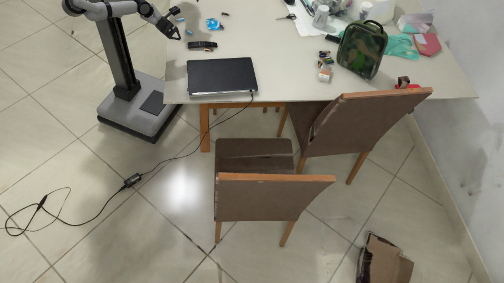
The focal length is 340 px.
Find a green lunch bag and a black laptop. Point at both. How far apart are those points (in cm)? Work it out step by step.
Green lunch bag: pixel (363, 54), depth: about 170.6 cm
Black laptop: pixel (240, 77), depth: about 172.3 cm
Difference in the image plane: about 62.2 cm
Depth difference = 172.3 - 170.6 = 1.7 cm
Total distance = sqrt(difference in the image plane^2 + depth difference^2) = sqrt(62.2^2 + 1.7^2) = 62.2 cm
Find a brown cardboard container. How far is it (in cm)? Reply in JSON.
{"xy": [398, 268], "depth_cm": 200.4}
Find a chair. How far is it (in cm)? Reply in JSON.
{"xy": [319, 127], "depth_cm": 168.5}
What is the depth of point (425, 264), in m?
2.045
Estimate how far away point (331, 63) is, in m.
1.849
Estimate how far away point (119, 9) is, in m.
1.455
